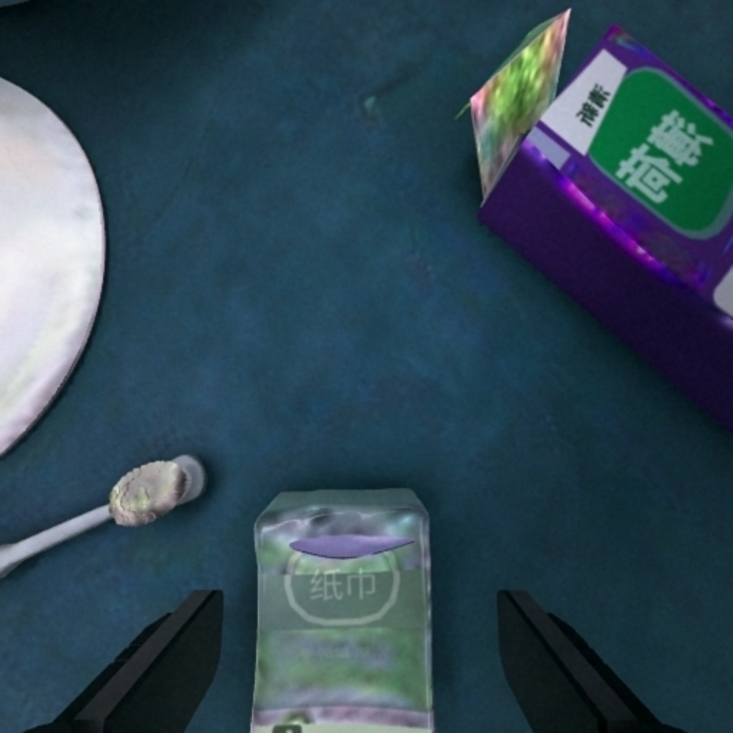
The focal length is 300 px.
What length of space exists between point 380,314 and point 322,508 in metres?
0.077

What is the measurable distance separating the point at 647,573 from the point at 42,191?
0.927 ft

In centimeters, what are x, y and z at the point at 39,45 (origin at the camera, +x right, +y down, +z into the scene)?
(-15.4, -15.1, 14.0)

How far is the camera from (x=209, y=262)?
0.128 meters

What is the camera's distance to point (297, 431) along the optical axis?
0.391 ft

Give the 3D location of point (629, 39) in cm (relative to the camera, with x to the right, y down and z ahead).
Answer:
(8.5, -10.6, 9.7)

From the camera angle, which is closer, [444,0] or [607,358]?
[607,358]

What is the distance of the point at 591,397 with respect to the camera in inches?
4.82

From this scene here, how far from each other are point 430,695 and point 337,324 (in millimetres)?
122

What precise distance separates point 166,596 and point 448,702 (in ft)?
0.362

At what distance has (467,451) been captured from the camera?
0.119 metres

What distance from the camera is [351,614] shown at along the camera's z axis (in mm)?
87

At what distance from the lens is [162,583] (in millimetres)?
112

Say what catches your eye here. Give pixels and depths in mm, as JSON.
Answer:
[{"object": "purple toothpaste box", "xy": [554, 178], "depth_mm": 96}, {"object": "toothbrush", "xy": [186, 470], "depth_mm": 109}]

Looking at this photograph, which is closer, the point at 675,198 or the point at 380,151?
the point at 675,198

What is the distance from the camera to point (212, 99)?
5.42 inches

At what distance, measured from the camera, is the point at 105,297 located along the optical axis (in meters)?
0.125

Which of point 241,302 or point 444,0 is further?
point 444,0
